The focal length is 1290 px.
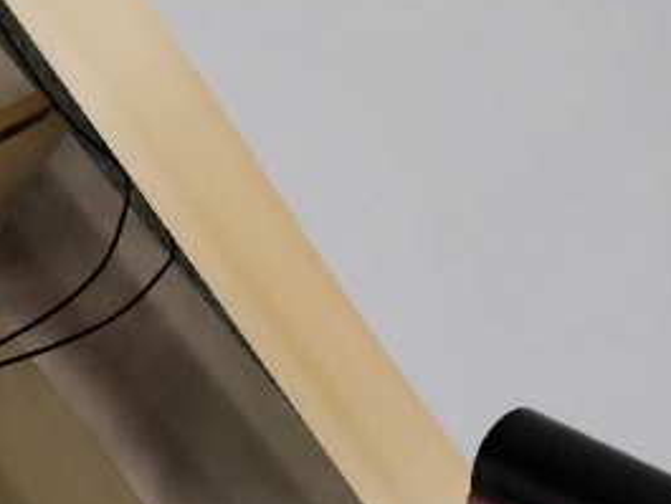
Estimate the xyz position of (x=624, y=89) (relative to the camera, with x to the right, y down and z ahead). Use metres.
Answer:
(0.074, -0.041, 0.334)

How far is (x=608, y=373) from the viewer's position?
15.12 inches

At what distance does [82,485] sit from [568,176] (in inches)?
50.45

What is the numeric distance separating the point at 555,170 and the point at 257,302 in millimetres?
185

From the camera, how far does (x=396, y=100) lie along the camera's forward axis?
386 millimetres

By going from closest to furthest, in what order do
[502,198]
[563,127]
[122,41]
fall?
[563,127], [502,198], [122,41]

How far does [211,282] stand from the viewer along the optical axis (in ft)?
1.736

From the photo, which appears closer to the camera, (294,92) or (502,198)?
(502,198)

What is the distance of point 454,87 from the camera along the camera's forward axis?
1.211 feet

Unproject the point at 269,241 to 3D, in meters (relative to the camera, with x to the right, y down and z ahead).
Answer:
(-0.025, -0.004, 0.492)

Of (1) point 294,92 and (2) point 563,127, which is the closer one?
(2) point 563,127

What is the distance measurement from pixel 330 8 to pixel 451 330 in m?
0.110

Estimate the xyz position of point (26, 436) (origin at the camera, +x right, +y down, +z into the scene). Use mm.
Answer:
(-373, 223, 1536)

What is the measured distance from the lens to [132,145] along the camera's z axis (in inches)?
20.40

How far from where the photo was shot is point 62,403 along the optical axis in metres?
1.576

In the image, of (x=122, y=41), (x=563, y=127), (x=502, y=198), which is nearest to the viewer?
(x=563, y=127)

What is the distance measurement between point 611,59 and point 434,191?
7.9cm

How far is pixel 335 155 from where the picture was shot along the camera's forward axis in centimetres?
41.3

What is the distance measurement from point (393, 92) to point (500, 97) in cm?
3.8

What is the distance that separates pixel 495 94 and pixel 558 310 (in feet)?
0.225

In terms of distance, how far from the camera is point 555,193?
0.364 meters

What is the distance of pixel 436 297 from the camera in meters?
0.415
